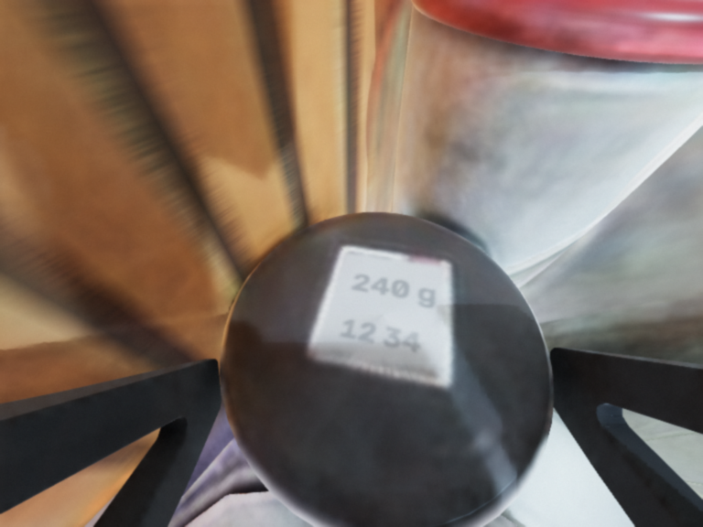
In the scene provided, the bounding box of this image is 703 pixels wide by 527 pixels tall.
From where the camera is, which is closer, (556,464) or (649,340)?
(649,340)

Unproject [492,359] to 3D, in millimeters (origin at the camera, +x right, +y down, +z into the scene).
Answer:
(33, 23, 63)

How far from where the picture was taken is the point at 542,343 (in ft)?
0.21

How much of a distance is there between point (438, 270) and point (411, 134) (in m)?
0.04

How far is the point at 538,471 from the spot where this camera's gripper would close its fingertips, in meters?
0.06

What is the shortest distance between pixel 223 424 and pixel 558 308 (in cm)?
11.9

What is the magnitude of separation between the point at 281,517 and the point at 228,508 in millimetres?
14

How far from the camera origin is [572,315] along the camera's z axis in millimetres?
81

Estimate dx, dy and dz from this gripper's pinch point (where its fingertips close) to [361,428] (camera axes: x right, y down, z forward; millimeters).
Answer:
(-7, 3, -18)

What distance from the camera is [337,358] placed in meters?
0.06

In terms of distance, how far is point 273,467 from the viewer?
0.05 meters

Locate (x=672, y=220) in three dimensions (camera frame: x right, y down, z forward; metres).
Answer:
(0.088, -0.012, 0.073)

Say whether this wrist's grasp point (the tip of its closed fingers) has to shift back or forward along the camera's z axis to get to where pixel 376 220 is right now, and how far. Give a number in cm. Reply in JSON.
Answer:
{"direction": "forward", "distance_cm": 1.9}

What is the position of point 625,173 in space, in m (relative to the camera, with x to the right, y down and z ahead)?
(0.068, -0.022, 0.066)

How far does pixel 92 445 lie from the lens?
0.04 metres

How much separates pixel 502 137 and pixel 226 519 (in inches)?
4.70

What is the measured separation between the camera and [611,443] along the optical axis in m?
0.05

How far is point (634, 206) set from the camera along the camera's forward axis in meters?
0.09

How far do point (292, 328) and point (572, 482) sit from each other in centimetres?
10.0

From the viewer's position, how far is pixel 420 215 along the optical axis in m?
0.10

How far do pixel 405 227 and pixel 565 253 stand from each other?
67 millimetres

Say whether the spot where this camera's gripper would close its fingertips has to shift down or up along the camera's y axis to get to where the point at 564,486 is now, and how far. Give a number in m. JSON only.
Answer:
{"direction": "down", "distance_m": 0.038}

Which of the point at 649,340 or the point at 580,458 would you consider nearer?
the point at 649,340

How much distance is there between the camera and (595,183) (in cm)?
6.7
